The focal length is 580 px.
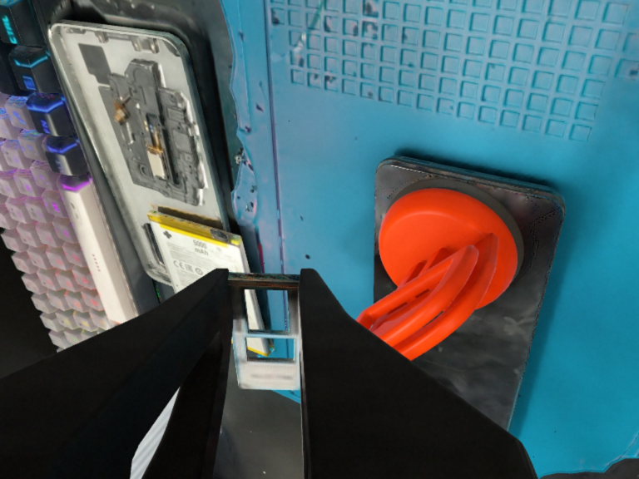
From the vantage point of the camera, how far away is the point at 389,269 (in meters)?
0.243

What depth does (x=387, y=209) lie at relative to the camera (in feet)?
0.803

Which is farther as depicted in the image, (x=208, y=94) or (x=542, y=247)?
(x=208, y=94)

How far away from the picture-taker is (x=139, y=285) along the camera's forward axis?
0.382 meters

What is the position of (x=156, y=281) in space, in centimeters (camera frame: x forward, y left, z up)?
(39.7, 11.2, -2.9)

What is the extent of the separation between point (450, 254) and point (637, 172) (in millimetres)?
70

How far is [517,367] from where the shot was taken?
0.860 ft

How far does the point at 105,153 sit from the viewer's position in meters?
0.325

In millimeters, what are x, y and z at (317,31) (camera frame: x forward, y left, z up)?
(229, 1, 83)

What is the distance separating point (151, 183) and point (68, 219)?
0.072 meters

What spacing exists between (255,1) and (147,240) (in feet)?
0.604

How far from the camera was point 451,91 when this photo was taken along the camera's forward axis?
0.714 feet

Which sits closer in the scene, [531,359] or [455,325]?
[455,325]

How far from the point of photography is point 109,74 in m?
0.282

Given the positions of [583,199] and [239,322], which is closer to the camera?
[239,322]

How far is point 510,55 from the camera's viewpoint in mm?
199
